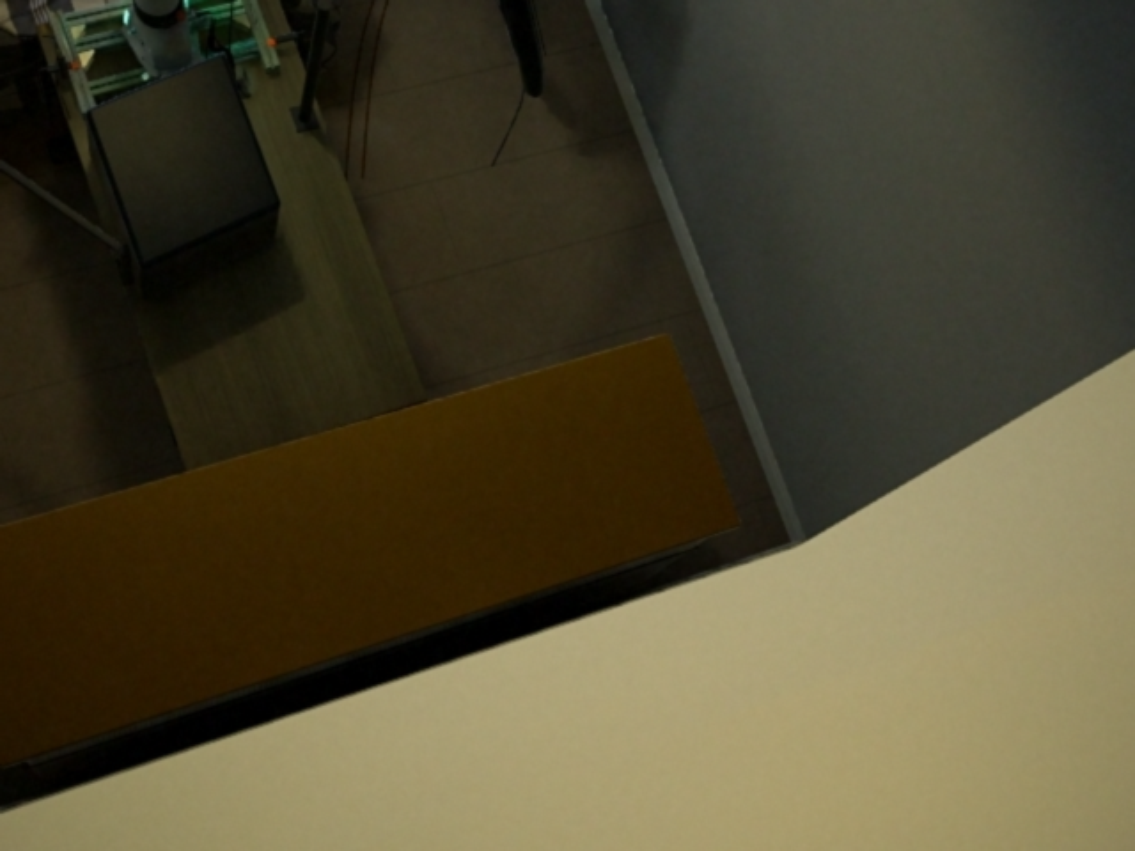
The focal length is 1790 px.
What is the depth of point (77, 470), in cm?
494.4
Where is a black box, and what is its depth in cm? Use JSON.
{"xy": [180, 231], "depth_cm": 416.8}
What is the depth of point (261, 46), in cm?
455.1
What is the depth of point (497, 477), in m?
4.30
